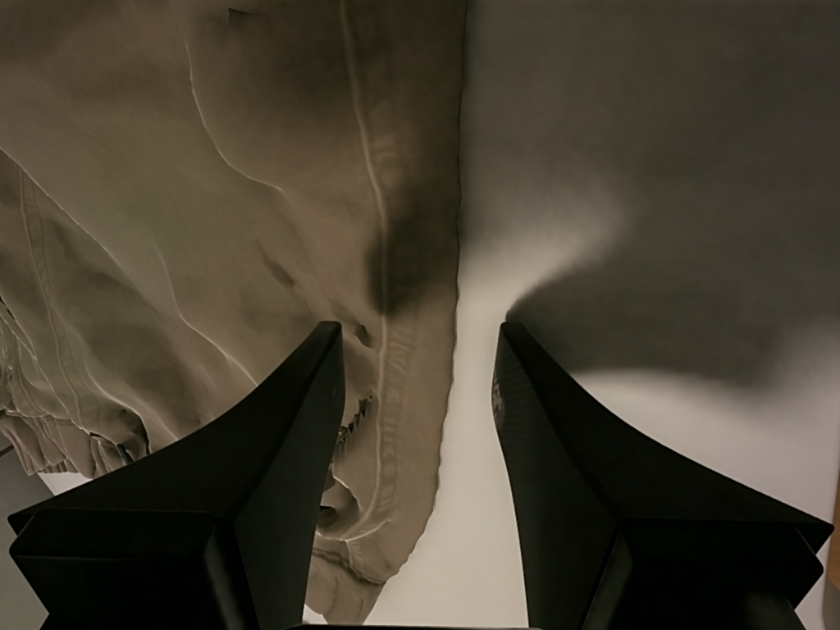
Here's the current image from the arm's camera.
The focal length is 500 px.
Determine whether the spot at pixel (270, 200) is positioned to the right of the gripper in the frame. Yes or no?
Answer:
No.
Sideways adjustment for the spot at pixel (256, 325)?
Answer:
1.9 inches left.
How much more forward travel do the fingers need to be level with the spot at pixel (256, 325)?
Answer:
About 1.0 inches.
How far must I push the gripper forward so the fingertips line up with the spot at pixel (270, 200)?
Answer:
About 1.0 inches.
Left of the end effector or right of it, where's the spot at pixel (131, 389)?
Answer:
Left.
